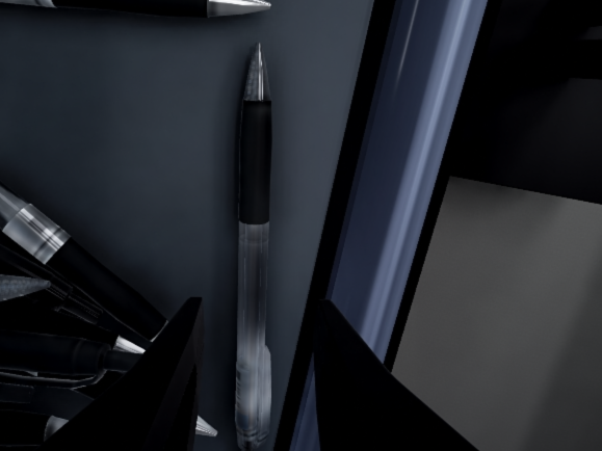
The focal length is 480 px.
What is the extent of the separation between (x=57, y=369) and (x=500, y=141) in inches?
39.40

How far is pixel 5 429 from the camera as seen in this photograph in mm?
143

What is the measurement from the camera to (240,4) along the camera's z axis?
11.9 cm

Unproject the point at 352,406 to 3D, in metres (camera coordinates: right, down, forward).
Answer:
(0.008, 0.028, 0.077)

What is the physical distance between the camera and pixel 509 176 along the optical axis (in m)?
1.01

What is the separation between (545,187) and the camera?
102.8 centimetres

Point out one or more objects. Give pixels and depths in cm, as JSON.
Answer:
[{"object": "black pen", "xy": [30, 359], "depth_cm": 12.3}, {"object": "clear pen", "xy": [255, 355], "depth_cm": 15.2}]

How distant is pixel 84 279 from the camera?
0.14 m

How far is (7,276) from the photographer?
11.6 centimetres

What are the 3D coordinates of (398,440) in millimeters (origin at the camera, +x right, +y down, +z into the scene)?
(13, 28, 65)

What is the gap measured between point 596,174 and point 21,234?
1132 millimetres

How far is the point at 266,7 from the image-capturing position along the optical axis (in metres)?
0.12

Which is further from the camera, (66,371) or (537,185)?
(537,185)

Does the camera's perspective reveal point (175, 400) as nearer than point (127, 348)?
Yes

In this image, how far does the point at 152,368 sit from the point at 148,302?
0.07 m

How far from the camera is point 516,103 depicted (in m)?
0.96

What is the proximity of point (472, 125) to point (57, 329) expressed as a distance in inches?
37.75
